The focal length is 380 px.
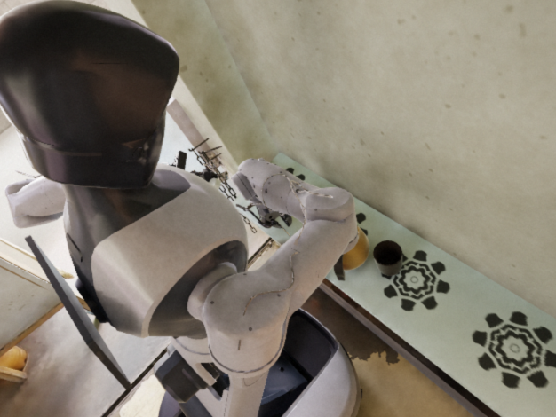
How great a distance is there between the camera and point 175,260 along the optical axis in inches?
21.63

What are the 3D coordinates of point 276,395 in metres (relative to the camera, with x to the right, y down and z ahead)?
(-0.005, 0.671, 1.377)

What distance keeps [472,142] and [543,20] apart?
0.244m

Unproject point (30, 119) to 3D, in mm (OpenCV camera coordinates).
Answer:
(-261, -94, 406)

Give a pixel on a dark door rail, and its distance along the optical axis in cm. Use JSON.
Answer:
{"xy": [116, 402], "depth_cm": 191.1}

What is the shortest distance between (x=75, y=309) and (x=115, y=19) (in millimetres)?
399

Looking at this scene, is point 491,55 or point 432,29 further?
point 432,29

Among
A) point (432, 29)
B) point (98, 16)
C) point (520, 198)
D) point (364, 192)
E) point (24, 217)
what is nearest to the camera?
point (98, 16)

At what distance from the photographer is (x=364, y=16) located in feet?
1.973

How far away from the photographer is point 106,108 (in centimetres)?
42.8

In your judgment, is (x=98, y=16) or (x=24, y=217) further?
(x=24, y=217)

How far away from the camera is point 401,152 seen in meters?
0.818

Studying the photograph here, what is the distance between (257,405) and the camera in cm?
116.7

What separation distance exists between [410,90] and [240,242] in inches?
15.33

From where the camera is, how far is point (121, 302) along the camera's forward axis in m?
0.572

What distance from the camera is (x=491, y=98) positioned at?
543mm

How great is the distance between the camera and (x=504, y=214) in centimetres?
72.0

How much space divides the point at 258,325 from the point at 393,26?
1.564 ft
